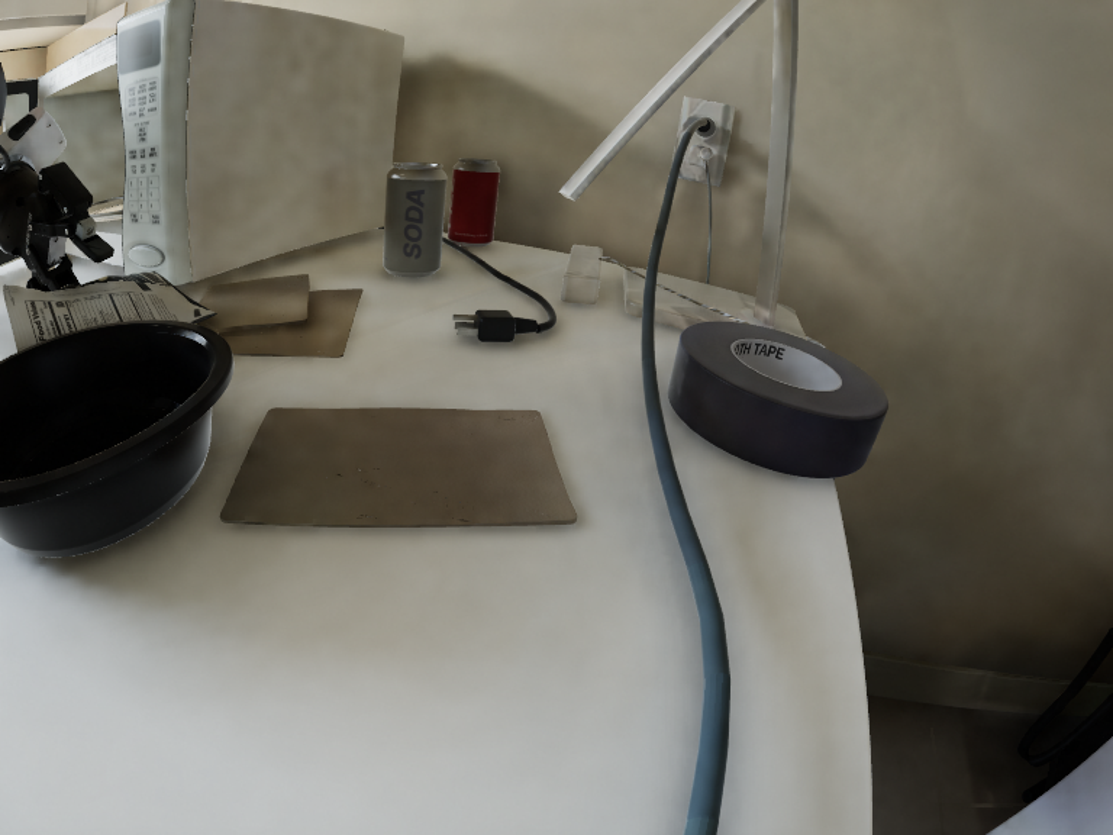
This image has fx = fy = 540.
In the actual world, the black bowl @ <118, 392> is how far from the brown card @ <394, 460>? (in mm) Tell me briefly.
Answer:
Just about 196 millimeters.
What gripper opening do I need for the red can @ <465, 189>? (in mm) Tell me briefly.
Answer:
Maybe 64 millimeters.
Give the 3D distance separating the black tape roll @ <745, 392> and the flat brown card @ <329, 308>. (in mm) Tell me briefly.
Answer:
353 millimeters
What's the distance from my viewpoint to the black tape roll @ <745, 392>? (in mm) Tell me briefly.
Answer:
About 298 millimeters.
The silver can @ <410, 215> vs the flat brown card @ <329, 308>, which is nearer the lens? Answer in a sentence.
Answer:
Pretty sure it's the flat brown card.
